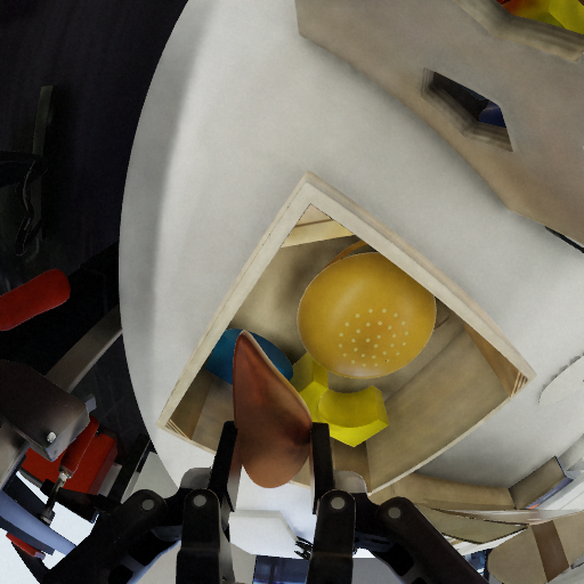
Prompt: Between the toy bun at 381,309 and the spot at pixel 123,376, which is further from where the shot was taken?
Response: the spot at pixel 123,376

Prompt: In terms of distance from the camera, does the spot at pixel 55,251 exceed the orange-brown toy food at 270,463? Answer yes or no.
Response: yes

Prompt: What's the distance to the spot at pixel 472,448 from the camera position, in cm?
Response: approx. 22.3 cm

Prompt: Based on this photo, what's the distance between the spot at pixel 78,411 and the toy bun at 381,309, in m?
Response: approx. 0.156 m

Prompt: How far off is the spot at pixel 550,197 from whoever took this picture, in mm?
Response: approx. 73 mm

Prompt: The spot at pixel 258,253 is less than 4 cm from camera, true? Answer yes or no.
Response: no

